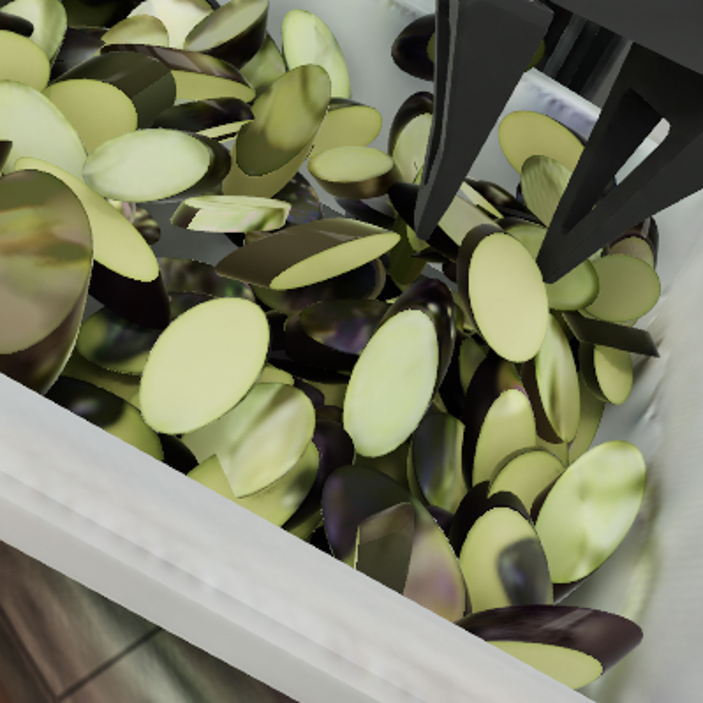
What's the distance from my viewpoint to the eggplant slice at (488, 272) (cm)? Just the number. 20.7
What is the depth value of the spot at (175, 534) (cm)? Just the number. 9.9
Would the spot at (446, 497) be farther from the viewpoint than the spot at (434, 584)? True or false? True.
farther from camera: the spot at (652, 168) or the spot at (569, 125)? spot at (569, 125)
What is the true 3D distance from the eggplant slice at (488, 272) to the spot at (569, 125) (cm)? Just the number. 9.6
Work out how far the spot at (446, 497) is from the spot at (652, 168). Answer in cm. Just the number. 10.5
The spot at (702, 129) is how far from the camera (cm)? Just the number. 15.4
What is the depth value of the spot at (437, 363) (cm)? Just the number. 18.3
